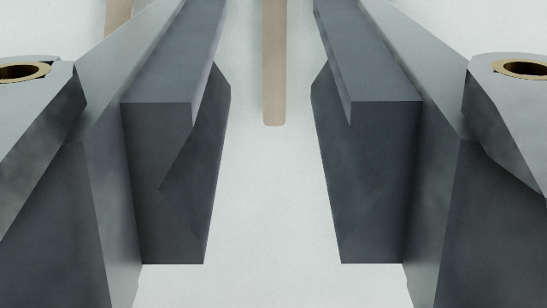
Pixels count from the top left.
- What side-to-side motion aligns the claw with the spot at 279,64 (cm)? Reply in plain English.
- My estimate is 0.2 centimetres right.
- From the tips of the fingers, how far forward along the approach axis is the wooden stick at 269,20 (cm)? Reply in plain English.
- Around 1.0 centimetres forward.
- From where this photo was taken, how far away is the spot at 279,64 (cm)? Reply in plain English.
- Maybe 12.2 centimetres.
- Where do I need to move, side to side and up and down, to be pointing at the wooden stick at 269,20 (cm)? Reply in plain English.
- About 0.0 centimetres left and 0.4 centimetres up.
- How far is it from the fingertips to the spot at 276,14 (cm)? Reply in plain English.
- It measures 1.2 centimetres.
